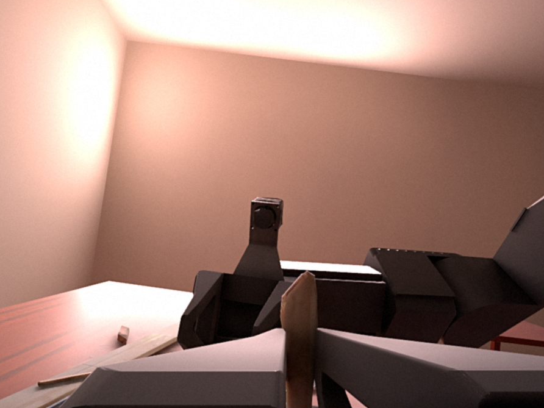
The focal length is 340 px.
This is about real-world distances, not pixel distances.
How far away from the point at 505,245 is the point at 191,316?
1.453 feet

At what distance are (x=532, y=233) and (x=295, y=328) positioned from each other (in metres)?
0.448

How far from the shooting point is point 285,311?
0.315ft

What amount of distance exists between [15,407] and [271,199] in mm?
357

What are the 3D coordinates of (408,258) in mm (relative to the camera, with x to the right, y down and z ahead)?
(181, 74, 450)

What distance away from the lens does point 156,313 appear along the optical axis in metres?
0.826

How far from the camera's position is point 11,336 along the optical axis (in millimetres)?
581

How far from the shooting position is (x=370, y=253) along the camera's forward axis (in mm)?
461

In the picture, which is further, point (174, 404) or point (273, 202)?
point (273, 202)

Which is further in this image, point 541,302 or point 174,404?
point 541,302

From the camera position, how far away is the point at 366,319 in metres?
0.403

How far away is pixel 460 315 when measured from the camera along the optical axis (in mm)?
400

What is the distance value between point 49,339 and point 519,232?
0.756 meters

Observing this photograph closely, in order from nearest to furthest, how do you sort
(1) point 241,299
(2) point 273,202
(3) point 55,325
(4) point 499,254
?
1. (1) point 241,299
2. (2) point 273,202
3. (4) point 499,254
4. (3) point 55,325

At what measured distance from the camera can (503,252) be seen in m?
0.455

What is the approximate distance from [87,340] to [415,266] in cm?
57.1

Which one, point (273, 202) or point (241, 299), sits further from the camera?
point (273, 202)

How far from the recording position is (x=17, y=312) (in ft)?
2.329

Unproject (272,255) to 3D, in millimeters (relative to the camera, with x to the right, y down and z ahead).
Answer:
(1, 45, 291)

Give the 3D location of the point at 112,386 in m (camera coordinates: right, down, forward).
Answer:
(-0.013, 0.015, 0.028)

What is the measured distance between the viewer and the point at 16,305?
0.754 metres

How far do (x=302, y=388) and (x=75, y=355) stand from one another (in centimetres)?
58.0

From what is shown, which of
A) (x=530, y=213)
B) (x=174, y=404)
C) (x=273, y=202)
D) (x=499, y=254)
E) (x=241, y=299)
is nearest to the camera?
(x=174, y=404)
